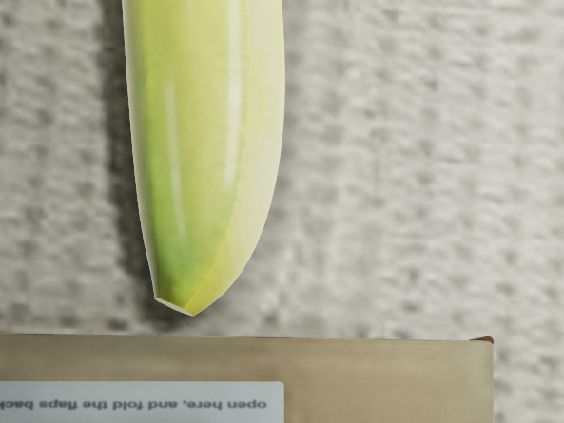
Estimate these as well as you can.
the yellow banana near [206, 205] further than 50cm from cam Answer: no
how far away is the point at [183, 105] from the camera in this shot
Measure in centimeters. Answer: around 21.8cm
Between the point at [164, 245] and the point at [55, 377], which is further from where the shot was taken? Answer: the point at [164, 245]
Compare the depth of the point at [188, 3] and the point at [205, 422]. Which is farther? Answer: the point at [188, 3]
What's the distance between the yellow banana near [206, 205] and the point at [205, 422]? Measure in centimeters. Answer: around 5.5cm
Estimate how far from the lens the point at [396, 383] is. Measure in centimeters. Answer: around 18.5cm
What's the range from the camera to the point at [94, 397]? Measure in centimeters. Answer: around 17.7cm
